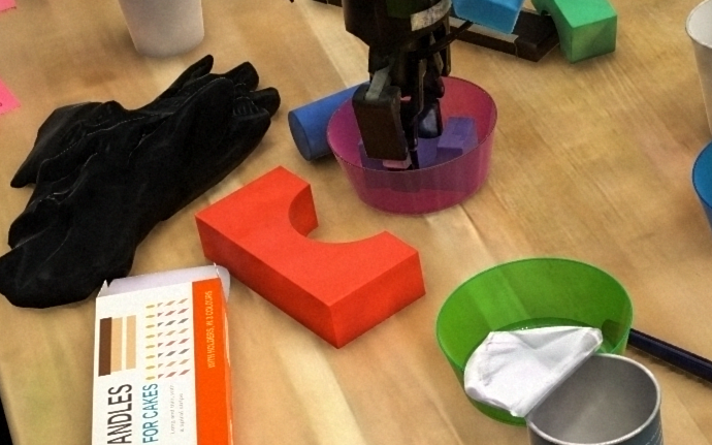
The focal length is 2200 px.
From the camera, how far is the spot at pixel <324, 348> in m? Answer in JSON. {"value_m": 1.42}
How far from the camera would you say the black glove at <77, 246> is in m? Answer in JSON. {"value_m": 1.50}
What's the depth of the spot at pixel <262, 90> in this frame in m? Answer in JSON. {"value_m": 1.63}
